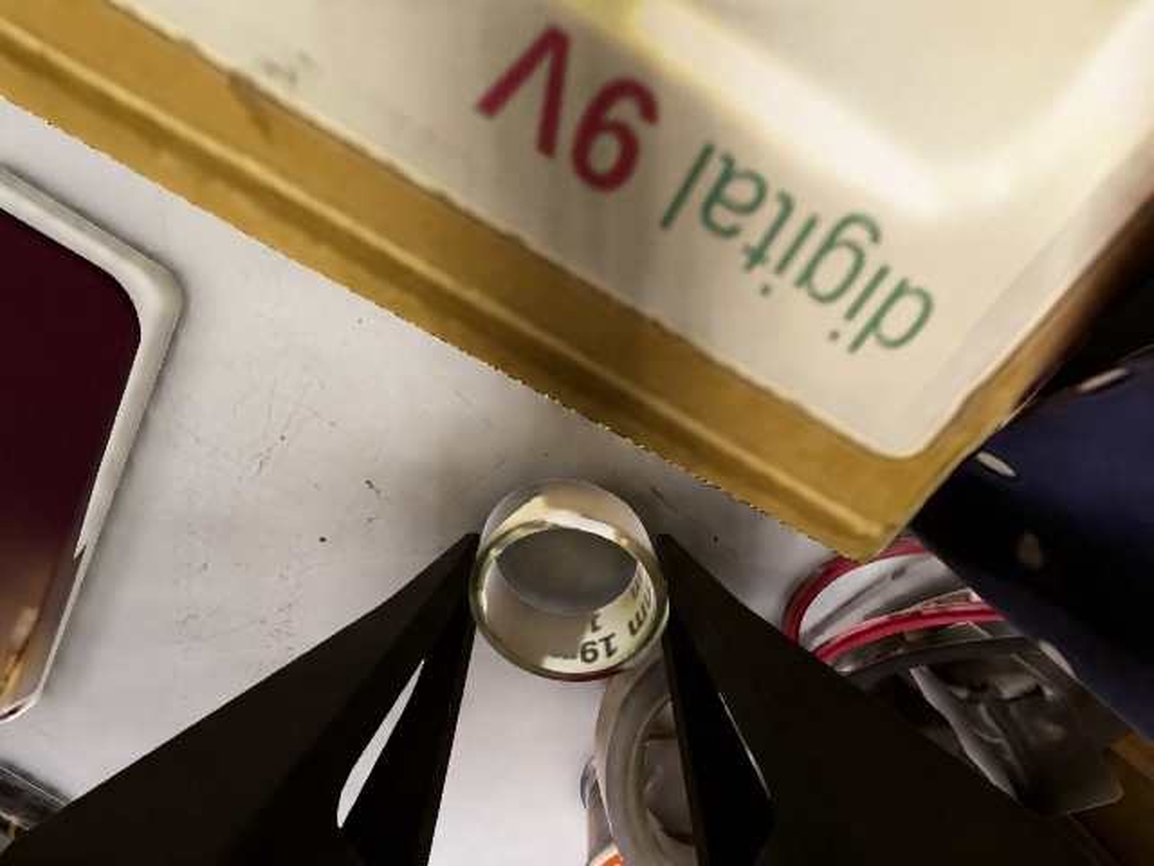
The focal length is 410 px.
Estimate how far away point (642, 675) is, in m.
0.11
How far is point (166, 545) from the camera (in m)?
0.12
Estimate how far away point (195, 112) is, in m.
0.04
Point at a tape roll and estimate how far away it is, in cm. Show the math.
Location: (534, 509)
Endpoints: (568, 479), (568, 681)
Apparent span = 681 - 479 = 202 px
Physical span: about 4.7 cm
Depth = focal length * physical span / apparent span = 410 * 4.7 / 202 = 9.5 cm
